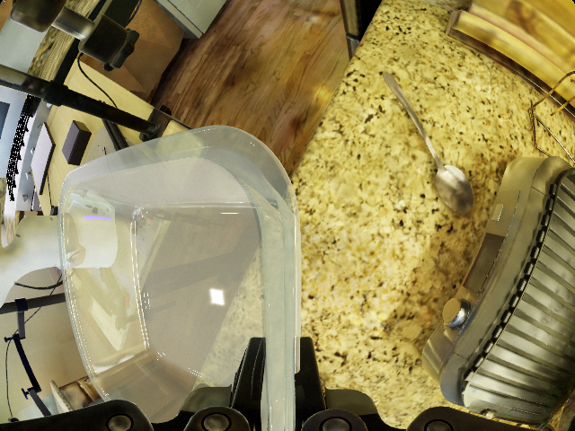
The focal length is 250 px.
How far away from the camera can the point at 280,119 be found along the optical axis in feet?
4.256

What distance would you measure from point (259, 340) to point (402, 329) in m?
0.266

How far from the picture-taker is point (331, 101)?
0.297m

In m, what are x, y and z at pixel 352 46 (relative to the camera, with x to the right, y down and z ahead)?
(0.180, -0.468, 0.552)

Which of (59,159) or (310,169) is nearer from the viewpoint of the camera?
(310,169)

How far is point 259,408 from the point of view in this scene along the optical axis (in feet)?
0.133

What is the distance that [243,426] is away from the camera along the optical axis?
0.032m

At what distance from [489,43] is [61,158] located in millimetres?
1295

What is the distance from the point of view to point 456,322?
190 mm

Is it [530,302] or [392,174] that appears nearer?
[530,302]

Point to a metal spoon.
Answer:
[449, 181]

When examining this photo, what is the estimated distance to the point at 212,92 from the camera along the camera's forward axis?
1.448 metres

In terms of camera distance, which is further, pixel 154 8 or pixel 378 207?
pixel 154 8

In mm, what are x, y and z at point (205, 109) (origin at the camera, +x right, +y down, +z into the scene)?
(-542, -702, 1458)

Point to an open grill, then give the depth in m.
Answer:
(457, 334), 0.186 m

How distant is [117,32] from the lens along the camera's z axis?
0.103 metres

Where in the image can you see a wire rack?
[532,106]

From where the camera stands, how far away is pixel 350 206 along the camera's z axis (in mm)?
288

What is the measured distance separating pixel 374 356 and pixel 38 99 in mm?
1821

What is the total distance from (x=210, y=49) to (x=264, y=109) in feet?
2.548
